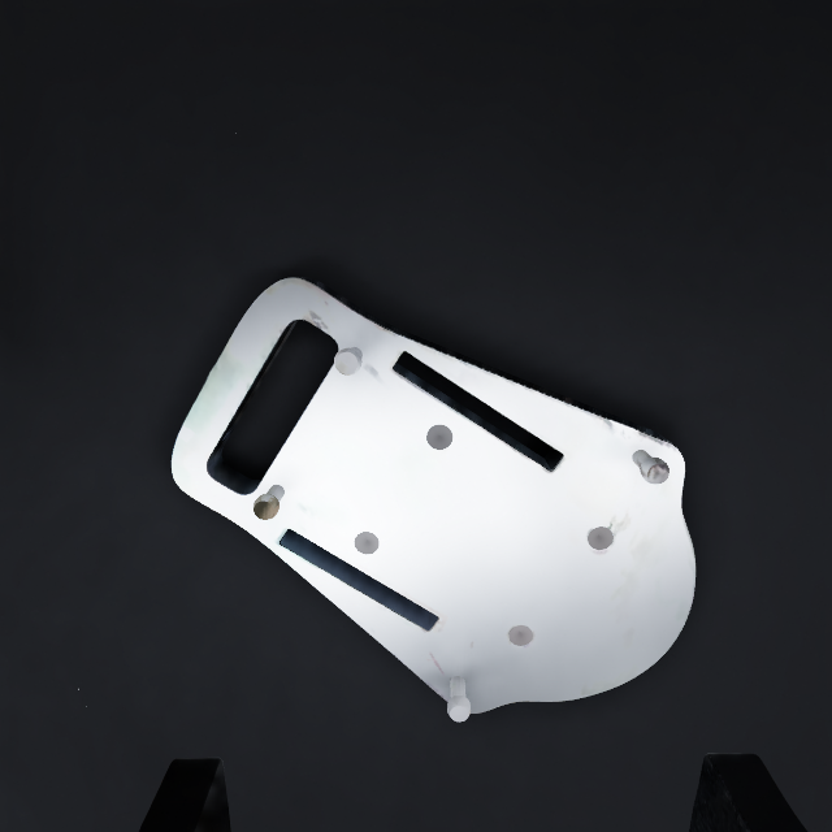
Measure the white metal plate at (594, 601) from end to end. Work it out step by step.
True size ≈ 28.2 cm
Endpoints: (188, 412), (679, 631)
Size in pixels = sqrt((679 - 188)^2 + (631 - 412)^2) = 538 px
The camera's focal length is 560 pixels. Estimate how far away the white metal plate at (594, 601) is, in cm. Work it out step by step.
Distance from the camera = focal length * true size / size in pixels = 560 * 28.2 / 538 = 29.4 cm
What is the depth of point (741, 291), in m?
0.278
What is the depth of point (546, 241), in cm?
27.5
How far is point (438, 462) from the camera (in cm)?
28.3
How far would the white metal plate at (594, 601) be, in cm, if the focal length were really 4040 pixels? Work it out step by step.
Distance from the camera = focal length * true size / size in pixels = 4040 * 28.2 / 538 = 211.8 cm
